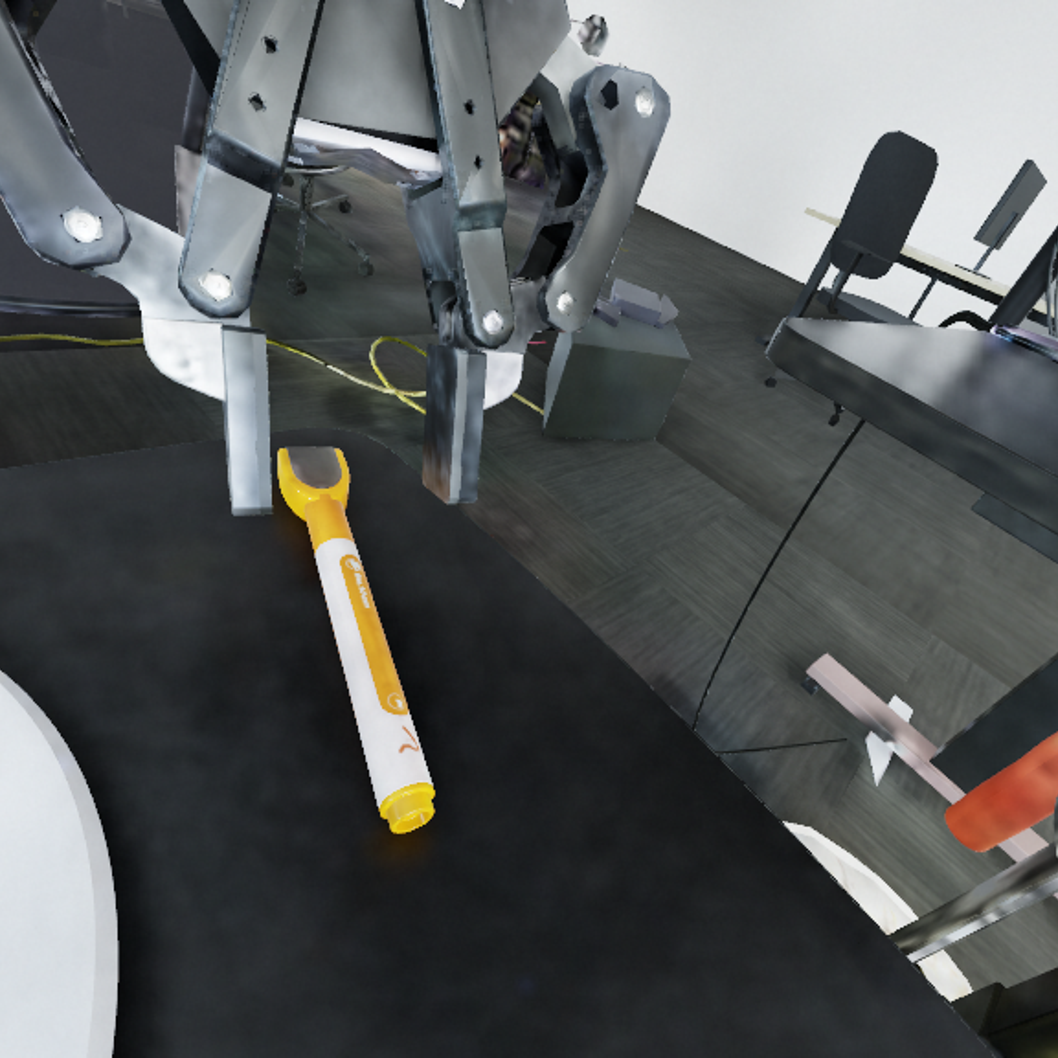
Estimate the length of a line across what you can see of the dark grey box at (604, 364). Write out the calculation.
Physical size ≈ 42.0 cm
Opposite edges: (555, 348), (677, 389)
Apparent size = √((677 - 555)² + (389 - 348)²) = 129 px
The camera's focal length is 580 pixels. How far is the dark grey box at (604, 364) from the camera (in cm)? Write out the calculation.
Distance = focal length · physical size / apparent size = 580 · 42.0 / 129 = 188.8 cm
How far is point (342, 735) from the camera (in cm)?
12.3
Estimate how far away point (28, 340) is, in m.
1.353
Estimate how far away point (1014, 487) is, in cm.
18.9
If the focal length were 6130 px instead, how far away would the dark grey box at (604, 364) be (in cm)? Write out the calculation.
Distance = focal length · physical size / apparent size = 6130 · 42.0 / 129 = 1995.8 cm
